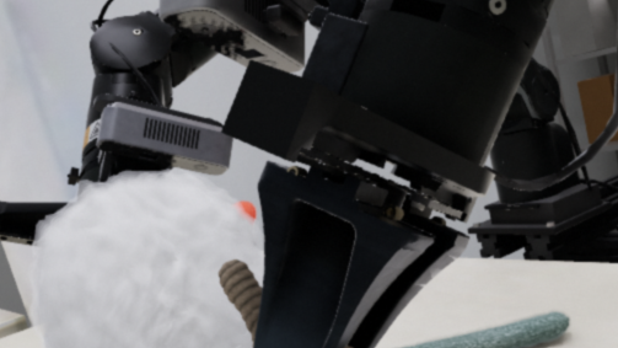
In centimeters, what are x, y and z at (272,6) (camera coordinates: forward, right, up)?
(23.8, -1.3, 5.9)

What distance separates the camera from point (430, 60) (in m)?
0.199

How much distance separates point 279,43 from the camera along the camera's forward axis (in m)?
0.253

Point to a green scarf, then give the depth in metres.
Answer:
(531, 336), 0.508 metres

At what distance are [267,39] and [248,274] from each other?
85 mm

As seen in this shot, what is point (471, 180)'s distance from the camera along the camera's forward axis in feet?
0.668

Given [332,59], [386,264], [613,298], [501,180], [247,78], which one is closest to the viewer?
[247,78]

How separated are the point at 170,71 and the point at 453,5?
0.350 meters

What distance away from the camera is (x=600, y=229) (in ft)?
2.618

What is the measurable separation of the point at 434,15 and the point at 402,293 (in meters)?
0.093

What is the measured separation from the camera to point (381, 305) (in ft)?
0.762

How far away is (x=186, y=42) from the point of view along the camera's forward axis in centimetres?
51.1

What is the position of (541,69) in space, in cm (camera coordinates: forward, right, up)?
(76.1, 25.8, 11.6)

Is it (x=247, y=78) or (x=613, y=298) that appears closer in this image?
(x=247, y=78)

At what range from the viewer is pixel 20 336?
983 mm

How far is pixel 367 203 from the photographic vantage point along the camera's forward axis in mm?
197

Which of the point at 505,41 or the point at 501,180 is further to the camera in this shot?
the point at 501,180

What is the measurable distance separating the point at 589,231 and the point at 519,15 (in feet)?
2.152
